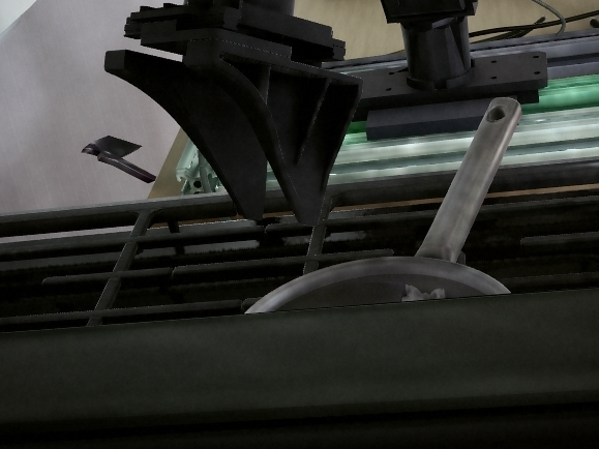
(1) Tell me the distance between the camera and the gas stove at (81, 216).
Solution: 38.3 inches
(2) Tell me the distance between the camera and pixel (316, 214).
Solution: 24.7 inches
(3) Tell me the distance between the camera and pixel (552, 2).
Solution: 58.0 inches
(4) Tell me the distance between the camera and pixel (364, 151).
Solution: 43.9 inches
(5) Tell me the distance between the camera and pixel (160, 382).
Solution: 12.4 inches
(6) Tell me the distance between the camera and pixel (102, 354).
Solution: 12.9 inches
